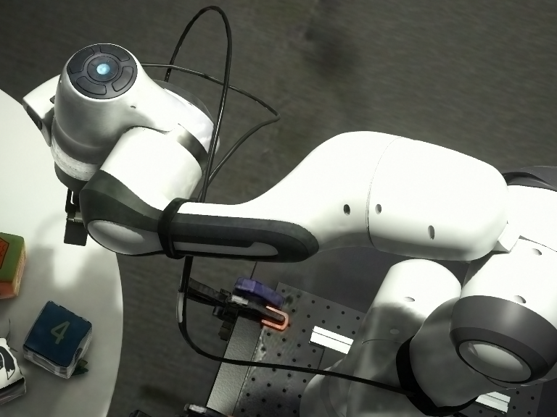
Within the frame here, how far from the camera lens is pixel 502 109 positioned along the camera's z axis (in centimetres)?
284.1

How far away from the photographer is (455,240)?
3.107 ft

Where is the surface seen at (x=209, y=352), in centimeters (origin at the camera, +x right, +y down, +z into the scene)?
(-15.9, 33.1, 246.5)

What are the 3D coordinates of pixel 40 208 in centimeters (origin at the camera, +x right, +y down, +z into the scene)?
(-38.9, -0.1, 175.7)

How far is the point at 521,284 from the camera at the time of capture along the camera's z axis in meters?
0.955

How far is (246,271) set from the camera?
8.376 ft

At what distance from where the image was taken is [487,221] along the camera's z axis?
0.942 meters

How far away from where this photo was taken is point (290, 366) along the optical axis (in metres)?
1.250

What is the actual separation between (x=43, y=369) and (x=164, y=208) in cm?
71.3

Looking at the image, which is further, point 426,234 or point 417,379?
point 417,379

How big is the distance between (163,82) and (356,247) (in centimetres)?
71.4

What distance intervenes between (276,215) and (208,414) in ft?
2.197

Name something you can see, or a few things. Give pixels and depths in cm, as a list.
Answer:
- patterned toy cube [48, 350]: 159.1 cm

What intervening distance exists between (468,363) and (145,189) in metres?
0.353

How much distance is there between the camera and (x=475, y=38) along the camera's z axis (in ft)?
9.552

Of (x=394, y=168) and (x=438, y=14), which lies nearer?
(x=394, y=168)

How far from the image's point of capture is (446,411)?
3.961 feet

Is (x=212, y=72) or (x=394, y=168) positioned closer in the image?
(x=394, y=168)
